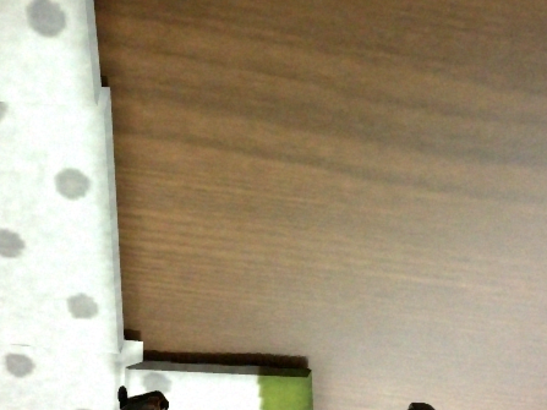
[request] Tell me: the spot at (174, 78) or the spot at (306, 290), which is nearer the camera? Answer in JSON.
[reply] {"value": "spot at (174, 78)"}
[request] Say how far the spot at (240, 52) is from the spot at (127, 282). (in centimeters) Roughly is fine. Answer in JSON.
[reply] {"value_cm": 7}
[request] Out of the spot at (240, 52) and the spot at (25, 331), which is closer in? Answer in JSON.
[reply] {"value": "spot at (240, 52)"}
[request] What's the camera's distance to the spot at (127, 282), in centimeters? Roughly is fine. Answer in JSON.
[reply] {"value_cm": 17}
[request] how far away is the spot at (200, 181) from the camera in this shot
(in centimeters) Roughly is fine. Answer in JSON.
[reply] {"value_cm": 16}
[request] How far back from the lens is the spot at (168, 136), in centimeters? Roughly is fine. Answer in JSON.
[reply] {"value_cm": 16}
